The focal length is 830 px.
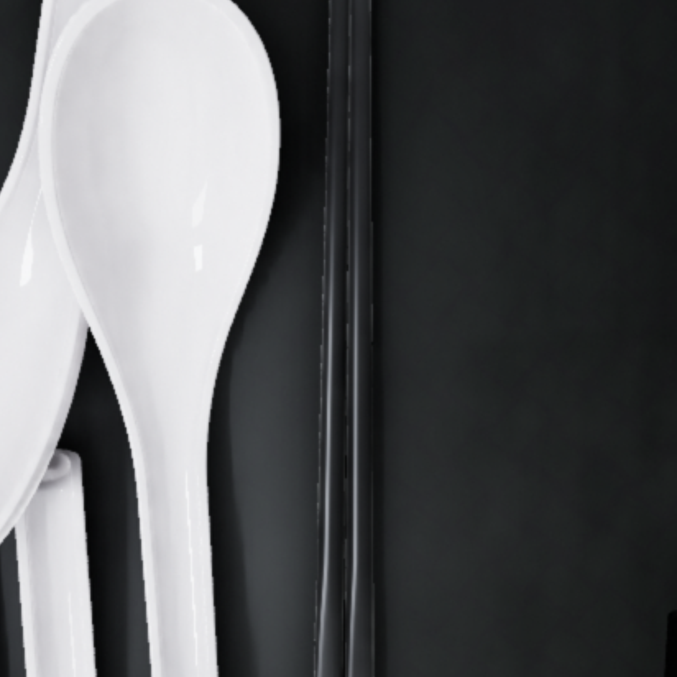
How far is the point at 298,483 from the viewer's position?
0.562 feet

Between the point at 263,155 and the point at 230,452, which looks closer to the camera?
the point at 263,155

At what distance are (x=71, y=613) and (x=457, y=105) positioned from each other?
126 mm

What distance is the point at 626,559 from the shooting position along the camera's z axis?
169mm

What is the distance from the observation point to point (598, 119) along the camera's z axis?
0.498 ft

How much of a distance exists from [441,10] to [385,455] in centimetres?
8.6

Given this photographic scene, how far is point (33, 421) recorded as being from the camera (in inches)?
6.27

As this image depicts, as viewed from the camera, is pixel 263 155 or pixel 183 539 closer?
pixel 263 155

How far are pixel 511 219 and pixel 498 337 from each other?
0.023 meters

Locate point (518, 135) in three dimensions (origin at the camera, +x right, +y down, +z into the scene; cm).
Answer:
(3.4, -3.8, 15.4)

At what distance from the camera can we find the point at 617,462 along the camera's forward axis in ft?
0.542

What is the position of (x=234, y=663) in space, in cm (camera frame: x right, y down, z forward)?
(-2.2, 6.9, 18.1)

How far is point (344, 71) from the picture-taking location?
149 mm

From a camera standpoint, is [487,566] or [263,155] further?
[487,566]

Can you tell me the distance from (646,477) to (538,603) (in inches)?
1.36

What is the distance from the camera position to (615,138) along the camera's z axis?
15.2cm

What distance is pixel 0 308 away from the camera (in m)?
0.165
